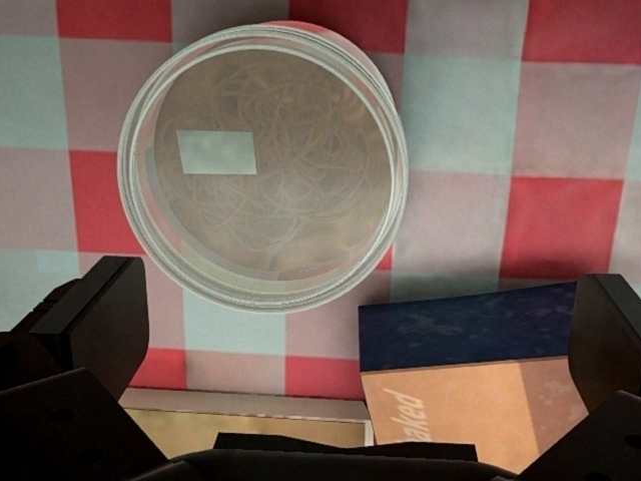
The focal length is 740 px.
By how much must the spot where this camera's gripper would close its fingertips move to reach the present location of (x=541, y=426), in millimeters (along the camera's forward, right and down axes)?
(95, 67, 51)

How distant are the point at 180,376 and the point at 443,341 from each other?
0.116m

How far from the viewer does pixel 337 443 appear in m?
0.301

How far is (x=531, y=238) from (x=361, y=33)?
98 mm

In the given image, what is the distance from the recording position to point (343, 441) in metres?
0.301

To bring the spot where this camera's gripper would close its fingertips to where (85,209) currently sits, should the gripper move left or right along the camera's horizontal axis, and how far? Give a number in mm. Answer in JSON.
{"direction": "left", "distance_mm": 99}

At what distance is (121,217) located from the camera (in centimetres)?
28.8

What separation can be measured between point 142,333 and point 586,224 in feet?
0.613

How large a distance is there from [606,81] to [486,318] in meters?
0.093

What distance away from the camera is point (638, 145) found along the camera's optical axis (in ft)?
0.858

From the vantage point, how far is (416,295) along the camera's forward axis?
28.8 cm

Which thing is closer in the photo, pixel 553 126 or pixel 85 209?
pixel 553 126

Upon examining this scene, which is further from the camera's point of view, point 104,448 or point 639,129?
point 639,129

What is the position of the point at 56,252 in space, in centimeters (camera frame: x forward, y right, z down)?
(29.5, -10.5, 0.5)

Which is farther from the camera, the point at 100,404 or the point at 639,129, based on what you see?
the point at 639,129

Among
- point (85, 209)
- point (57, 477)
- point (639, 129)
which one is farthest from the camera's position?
point (85, 209)

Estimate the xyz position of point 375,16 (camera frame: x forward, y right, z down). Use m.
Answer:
(0.257, 0.019, -0.078)

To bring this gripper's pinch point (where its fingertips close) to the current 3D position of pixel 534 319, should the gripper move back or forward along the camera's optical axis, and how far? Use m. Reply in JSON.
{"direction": "forward", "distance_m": 0.109}

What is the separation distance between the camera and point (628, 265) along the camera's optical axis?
278 mm

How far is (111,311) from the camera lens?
5.14 inches

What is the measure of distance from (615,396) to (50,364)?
0.073 m

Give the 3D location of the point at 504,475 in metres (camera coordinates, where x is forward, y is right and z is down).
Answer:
(0.081, 0.020, 0.026)

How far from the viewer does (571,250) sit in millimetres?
279

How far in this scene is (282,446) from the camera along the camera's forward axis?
8.8 cm

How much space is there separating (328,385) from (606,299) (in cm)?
19.2

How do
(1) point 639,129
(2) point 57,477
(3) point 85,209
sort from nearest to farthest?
(2) point 57,477
(1) point 639,129
(3) point 85,209

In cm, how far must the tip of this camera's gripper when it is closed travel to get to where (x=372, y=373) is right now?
10.0
